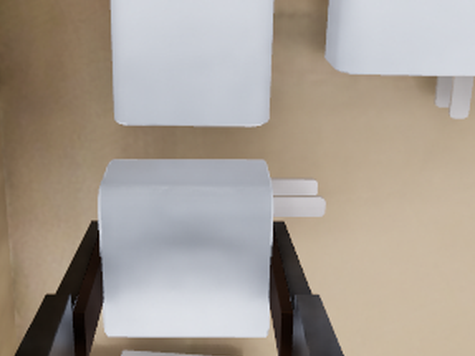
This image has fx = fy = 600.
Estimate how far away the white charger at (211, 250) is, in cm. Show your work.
True size ≈ 5.2 cm
Edge pixels: (211, 159), (211, 335)
Size in the image = 335 - 159 = 176 px
Distance from the camera = focal length · true size / size in the image = 600 · 5.2 / 176 = 17.7 cm
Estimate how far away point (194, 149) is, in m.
0.225
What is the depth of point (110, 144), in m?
0.224
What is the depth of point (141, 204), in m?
0.170
